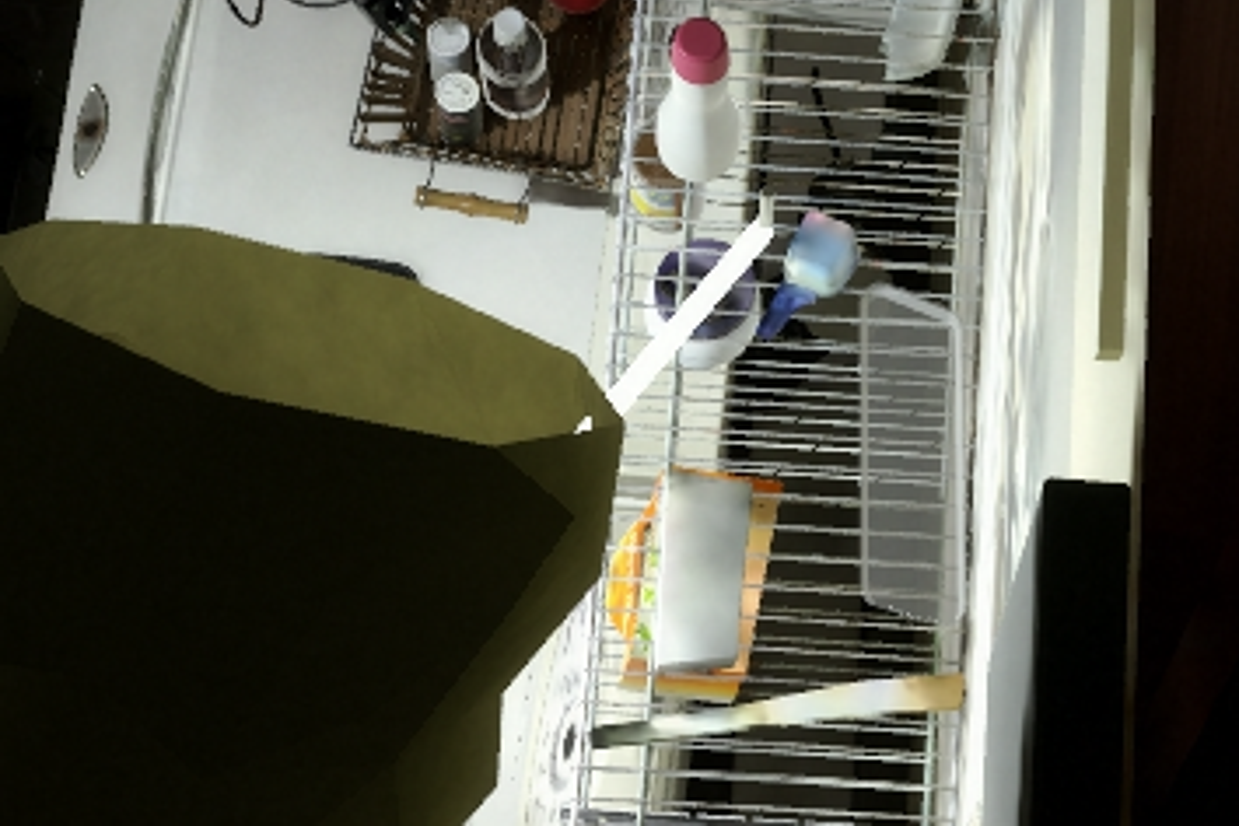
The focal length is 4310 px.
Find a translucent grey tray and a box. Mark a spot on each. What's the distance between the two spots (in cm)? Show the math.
Translucent grey tray: at (904, 400), depth ≈ 346.0 cm
Box: at (705, 526), depth ≈ 337.7 cm
Gap across the image ≈ 17.9 cm
Depth gap = 346.0 − 337.7 = 8.3 cm
Total distance = √(gap across the image² + depth gap²) = √(17.9² + 8.3²) = 19.7 cm
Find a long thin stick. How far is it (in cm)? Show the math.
Location: (866, 698)
Opposite edges: (588, 731), (965, 688)
Span in pixels = √((965 − 588)² + (731 − 688)²) = 379 px
Physical span ≈ 29.5 cm
Distance = focal length × physical span / span in pixels = 4310 × 29.5 / 379 = 335.5 cm
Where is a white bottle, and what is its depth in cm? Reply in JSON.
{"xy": [698, 54], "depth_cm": 330.8}
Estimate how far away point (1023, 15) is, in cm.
367.2
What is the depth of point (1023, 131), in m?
3.56
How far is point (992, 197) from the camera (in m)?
3.96
